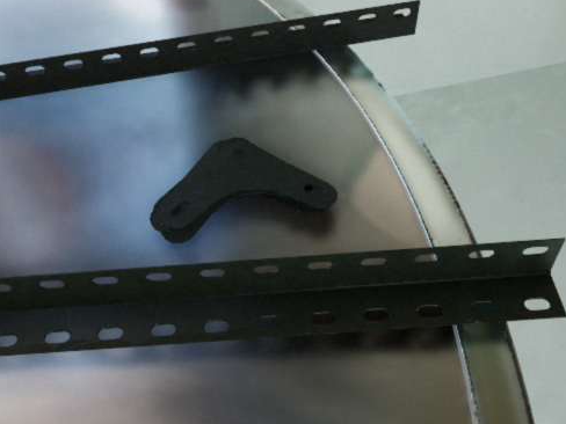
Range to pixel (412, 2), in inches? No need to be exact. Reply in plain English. 18 inches.
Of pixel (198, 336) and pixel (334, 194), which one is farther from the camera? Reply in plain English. Pixel (334, 194) is further.
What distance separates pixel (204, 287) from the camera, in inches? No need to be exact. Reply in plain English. That's 13 inches.
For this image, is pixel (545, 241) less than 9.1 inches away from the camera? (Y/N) N
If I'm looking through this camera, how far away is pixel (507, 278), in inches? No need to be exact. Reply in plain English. I'd say 13 inches.
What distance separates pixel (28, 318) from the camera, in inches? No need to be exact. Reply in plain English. 12 inches.
